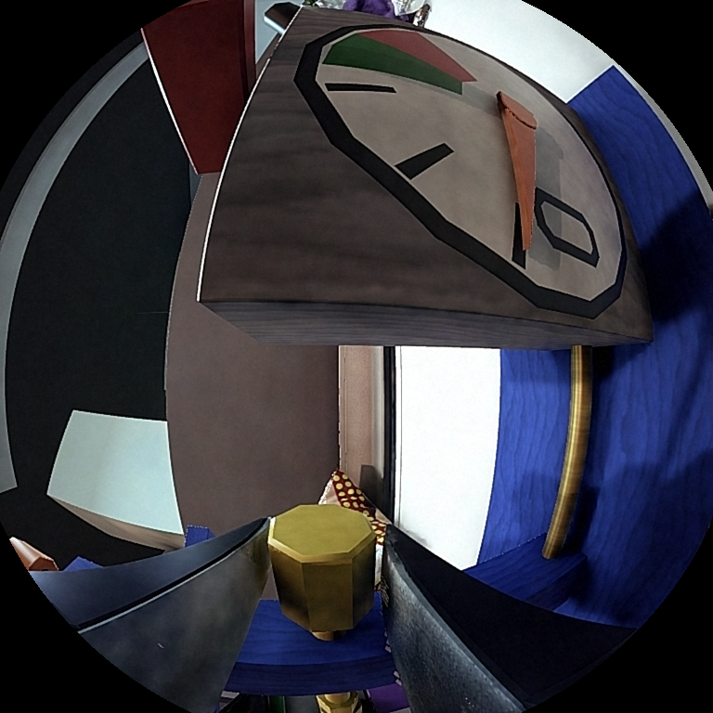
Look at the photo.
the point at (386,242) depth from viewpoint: 2.8 centimeters
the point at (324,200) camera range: 2.6 centimeters
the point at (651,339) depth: 4.5 centimeters
